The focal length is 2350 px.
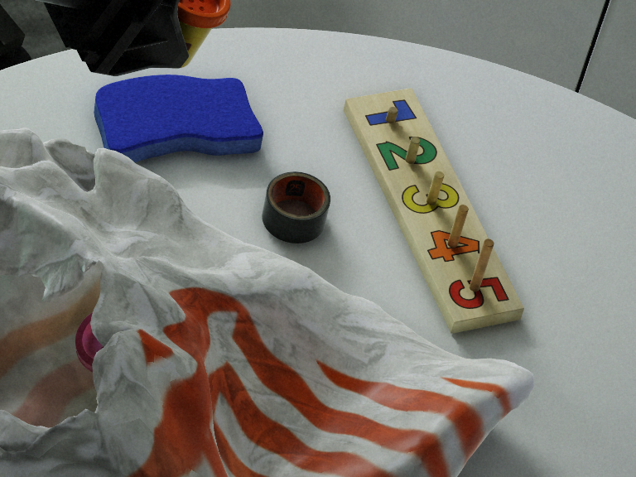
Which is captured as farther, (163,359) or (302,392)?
(302,392)

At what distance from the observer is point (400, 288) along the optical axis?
1.662m

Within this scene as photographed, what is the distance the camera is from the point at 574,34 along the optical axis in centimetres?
239.7

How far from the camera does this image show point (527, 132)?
70.07 inches

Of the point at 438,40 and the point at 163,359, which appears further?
the point at 438,40

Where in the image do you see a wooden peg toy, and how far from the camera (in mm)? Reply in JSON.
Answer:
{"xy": [423, 204], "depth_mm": 1698}

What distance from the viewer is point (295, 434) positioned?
1.506 meters

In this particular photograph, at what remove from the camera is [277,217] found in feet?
5.442

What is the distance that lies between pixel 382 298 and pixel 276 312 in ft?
0.454

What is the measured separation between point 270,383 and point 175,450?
16.8cm

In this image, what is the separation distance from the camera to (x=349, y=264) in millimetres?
1669

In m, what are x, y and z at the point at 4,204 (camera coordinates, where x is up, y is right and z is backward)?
(0.021, -0.199, -1.498)

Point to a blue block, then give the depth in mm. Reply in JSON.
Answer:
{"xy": [217, 113], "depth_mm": 1718}

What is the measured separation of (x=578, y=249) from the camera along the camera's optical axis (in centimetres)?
171.1

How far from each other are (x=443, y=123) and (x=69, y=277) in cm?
41.4

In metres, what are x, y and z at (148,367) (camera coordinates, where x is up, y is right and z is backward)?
(-0.075, -0.099, -1.378)

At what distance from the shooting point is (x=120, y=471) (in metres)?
1.335

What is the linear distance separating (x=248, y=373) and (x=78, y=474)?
21.2 cm
